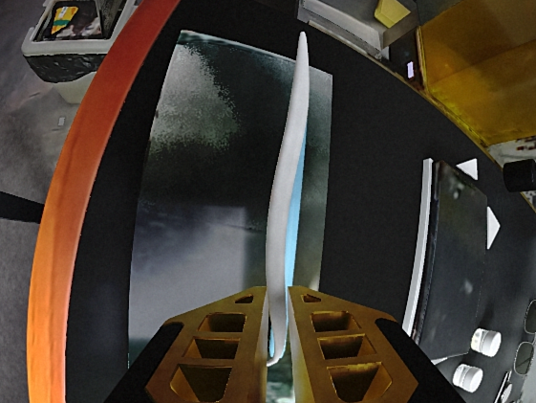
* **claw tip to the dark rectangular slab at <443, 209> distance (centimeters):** 14.8
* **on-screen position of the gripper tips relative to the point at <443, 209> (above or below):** below
